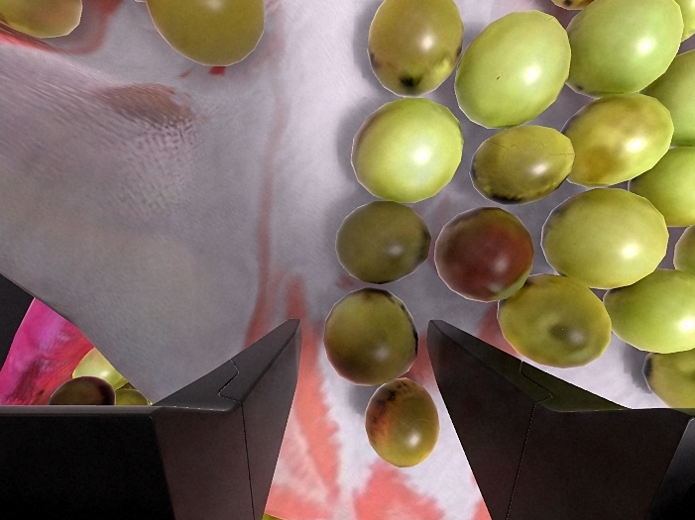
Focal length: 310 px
need distance point (78, 408) to the round fruit near (367, 318)
Use millimeters. Number only. 70
From the camera, how far is point (260, 21)? Use millimeters. Number only. 98
What's the camera's distance to the round fruit near (367, 318)? Use millimeters. Number only. 94
Which is the far one, point (78, 408) or point (76, 345)? point (76, 345)
dist point (669, 44) to point (410, 324)? Use millimeters. Number only. 114
What's the distance to point (410, 324) from the camera position? Use millimeters. Number only. 100
is point (532, 14) closer than 60 mm to the camera No.
Compute the depth of point (387, 111) in camera coordinates. Use millimeters. Number only. 93
